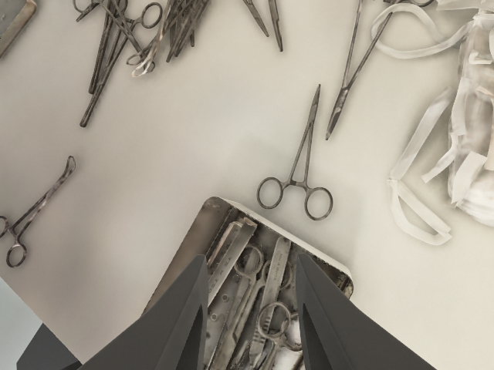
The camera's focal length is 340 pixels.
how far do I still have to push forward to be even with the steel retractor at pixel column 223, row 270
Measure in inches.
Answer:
The steel retractor at pixel column 223, row 270: 5.1 inches.
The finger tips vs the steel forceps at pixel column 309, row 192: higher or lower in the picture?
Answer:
The finger tips are lower in the picture.
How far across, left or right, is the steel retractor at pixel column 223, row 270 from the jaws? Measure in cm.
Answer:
2.1 centimeters left or so.
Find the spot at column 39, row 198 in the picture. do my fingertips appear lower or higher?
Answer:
In the picture, the fingertips appear lower than the spot at column 39, row 198.
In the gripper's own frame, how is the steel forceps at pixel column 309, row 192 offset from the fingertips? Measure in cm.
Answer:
Move 5.2 centimeters right, 7.5 centimeters down and 16.6 centimeters forward.
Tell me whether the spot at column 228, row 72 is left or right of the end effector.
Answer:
Left.
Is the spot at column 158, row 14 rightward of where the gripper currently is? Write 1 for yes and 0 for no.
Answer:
0
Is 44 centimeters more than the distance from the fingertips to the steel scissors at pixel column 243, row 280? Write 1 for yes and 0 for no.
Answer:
1
